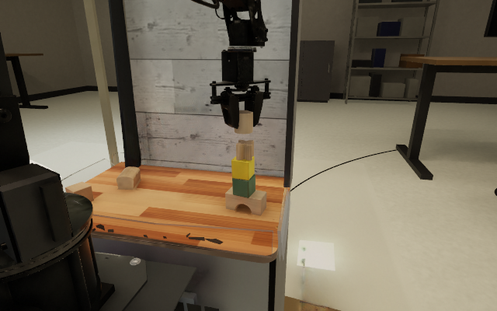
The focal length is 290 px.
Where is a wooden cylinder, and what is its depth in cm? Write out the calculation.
Location: (247, 127)
Endpoints: (243, 110), (243, 134)
Size in pixels = 134 - 110 = 24 px
Actual size ≈ 3.5 cm
Distance = focal length * actual size / size in pixels = 290 * 3.5 / 24 = 42.3 cm
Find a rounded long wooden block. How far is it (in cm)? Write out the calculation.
Location: (133, 175)
Endpoints: (117, 178), (140, 178)
Size in pixels = 140 - 117 = 23 px
Actual size ≈ 4.5 cm
Distance = focal length * actual size / size in pixels = 290 * 4.5 / 23 = 56.7 cm
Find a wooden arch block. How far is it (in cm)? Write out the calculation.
Location: (258, 207)
Endpoints: (225, 196), (266, 204)
Size in pixels = sqrt((266 - 225)^2 + (204 - 196)^2) = 42 px
Actual size ≈ 6.7 cm
Distance = focal length * actual size / size in pixels = 290 * 6.7 / 42 = 46.3 cm
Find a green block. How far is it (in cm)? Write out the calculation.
Location: (245, 187)
Endpoints: (232, 186), (255, 186)
Size in pixels = 255 - 232 = 23 px
Actual size ≈ 3.7 cm
Distance = focal length * actual size / size in pixels = 290 * 3.7 / 23 = 46.7 cm
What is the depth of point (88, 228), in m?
0.230
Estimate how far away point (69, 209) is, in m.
0.237
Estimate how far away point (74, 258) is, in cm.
21.2
